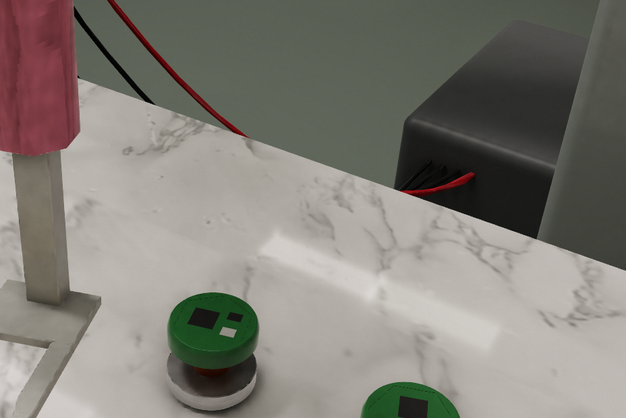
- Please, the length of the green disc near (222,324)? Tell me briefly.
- Around 4.0 centimetres, longest side.
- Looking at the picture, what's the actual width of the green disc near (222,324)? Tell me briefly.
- 2.8 centimetres wide.
